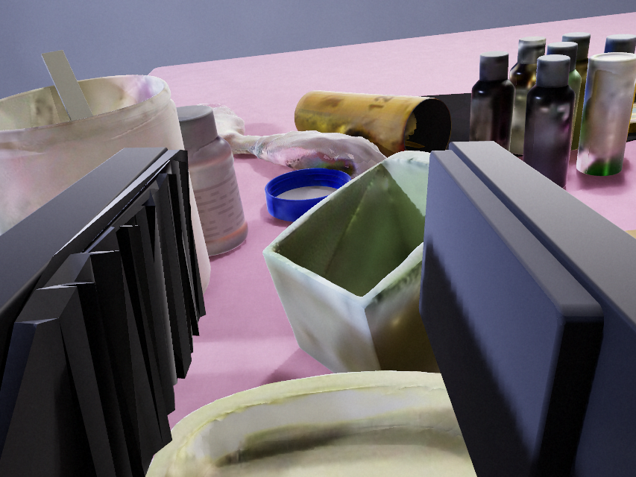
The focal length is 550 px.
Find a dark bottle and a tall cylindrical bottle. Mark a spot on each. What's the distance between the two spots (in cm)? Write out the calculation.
Dark bottle: pixel (489, 106), depth ~ 42.1 cm
Tall cylindrical bottle: pixel (604, 123), depth ~ 41.1 cm
Difference across the image ~ 8.4 cm
Depth difference = 42.1 - 41.1 = 1.0 cm
Straight-line distance = sqrt(difference across the image**2 + depth difference**2) = sqrt(8.4**2 + 1.0**2) = 8.5 cm
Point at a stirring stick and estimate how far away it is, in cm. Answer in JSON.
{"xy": [57, 62], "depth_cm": 33.7}
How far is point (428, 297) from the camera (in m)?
0.081
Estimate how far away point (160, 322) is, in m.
0.065
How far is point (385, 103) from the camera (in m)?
0.468
